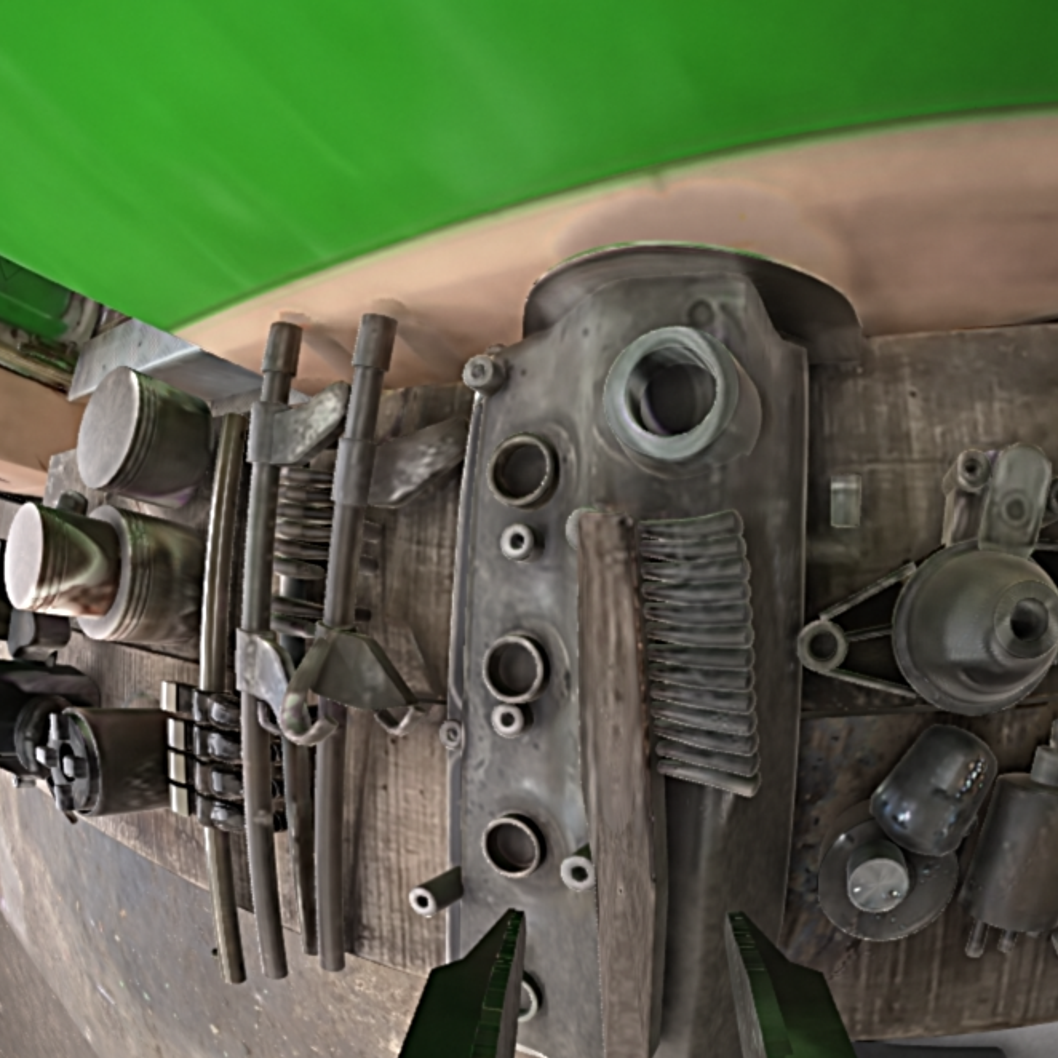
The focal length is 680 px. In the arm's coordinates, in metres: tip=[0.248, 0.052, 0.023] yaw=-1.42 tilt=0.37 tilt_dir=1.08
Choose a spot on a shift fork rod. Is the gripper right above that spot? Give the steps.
Shift fork rod: pixel (338, 675)
Spot straight below the gripper: (685, 843)
Gap right in the picture ≈ -0.148 m
Gap up in the picture ≈ 0.045 m
Picture right, in the arm's axes = (cos(yaw), sin(yaw)) = (cos(-1.42), sin(-1.42)) = (0.150, -0.989)
Picture up, in the arm's axes = (-sin(yaw), cos(yaw)) = (0.989, 0.150)
Move = gap right × picture right + gap up × picture up = -0.148 × (0.150, -0.989) + 0.045 × (0.989, 0.150) = (0.022, 0.153) m
Target = tip + move = (0.248, 0.052) + (0.022, 0.153) = (0.270, 0.205) m
Length of the move = √(0.022² + 0.153²) = 0.155 m
Lined up (within 0.02 m)? 0.155 ≥ 0.02, so no
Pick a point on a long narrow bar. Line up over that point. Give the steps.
Long narrow bar: pixel (611, 759)
Spot straight below the gripper: (685, 843)
Gap right in the picture ≈ -0.015 m
Gap up in the picture ≈ 0.032 m
Picture right, in the arm's axes = (cos(yaw), sin(yaw)) = (cos(-1.42), sin(-1.42)) = (0.150, -0.989)
Picture up, in the arm's axes = (-sin(yaw), cos(yaw)) = (0.989, 0.150)
Move = gap right × picture right + gap up × picture up = -0.015 × (0.150, -0.989) + 0.032 × (0.989, 0.150) = (0.029, 0.020) m
Target = tip + move = (0.248, 0.052) + (0.029, 0.020) = (0.277, 0.072) m
Length of the move = √(0.029² + 0.020²) = 0.035 m
Lined up before moving (within 0.02 m)? 0.035 ≥ 0.02, so no
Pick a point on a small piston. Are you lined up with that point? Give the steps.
Small piston: pixel (48, 553)
Spot straight below the gripper: (685, 843)
Gap right in the picture ≈ -0.302 m
Gap up in the picture ≈ 0.082 m
Picture right, in the arm's axes = (cos(yaw), sin(yaw)) = (cos(-1.42), sin(-1.42)) = (0.150, -0.989)
Picture up, in the arm's axes = (-sin(yaw), cos(yaw)) = (0.989, 0.150)
Move = gap right × picture right + gap up × picture up = -0.302 × (0.150, -0.989) + 0.082 × (0.989, 0.150) = (0.036, 0.311) m
Target = tip + move = (0.248, 0.052) + (0.036, 0.311) = (0.284, 0.363) m
Length of the move = √(0.036² + 0.311²) = 0.313 m
Lined up (within 0.02 m)? 0.313 ≥ 0.02, so no
